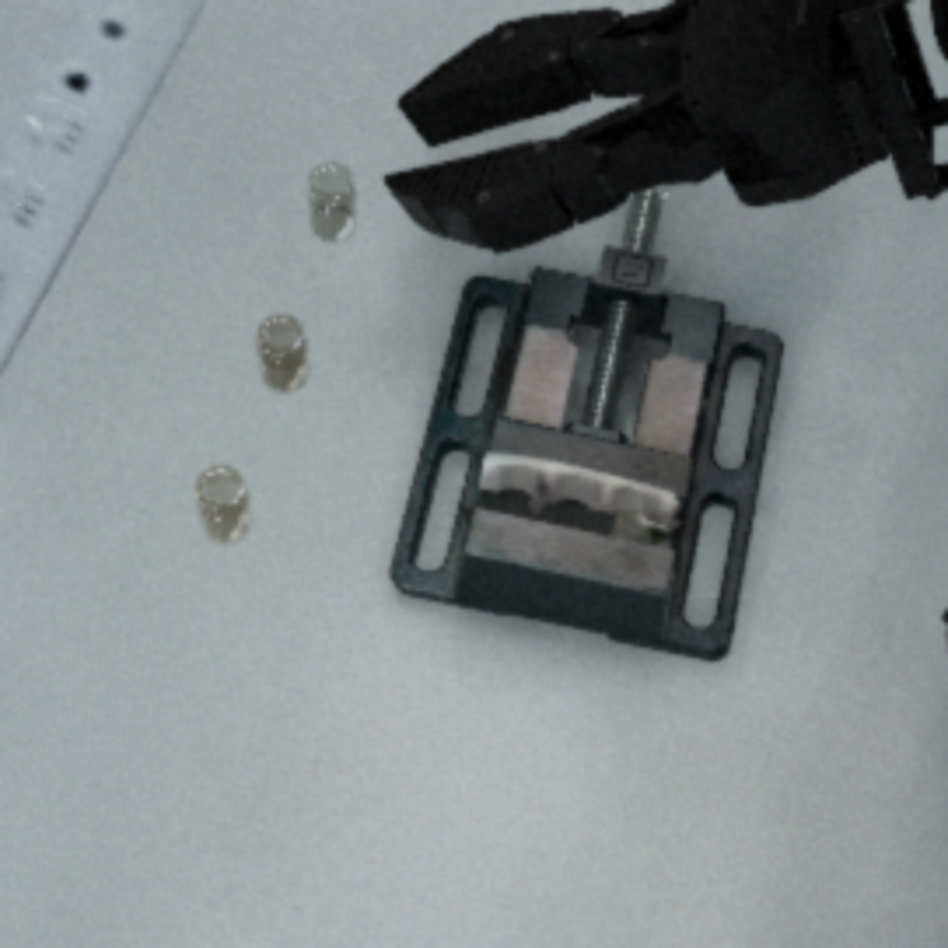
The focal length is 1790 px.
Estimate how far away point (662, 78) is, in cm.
67.9
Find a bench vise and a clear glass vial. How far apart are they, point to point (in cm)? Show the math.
Bench vise: pixel (529, 491), depth ~ 69.4 cm
Clear glass vial: pixel (323, 208), depth ~ 75.1 cm
Difference across the image ~ 15.0 cm
Depth difference = 75.1 - 69.4 = 5.7 cm
Total distance = sqrt(difference across the image**2 + depth difference**2) = sqrt(15.0**2 + 5.7**2) = 16.0 cm
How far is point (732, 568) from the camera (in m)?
0.703
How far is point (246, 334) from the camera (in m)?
0.753
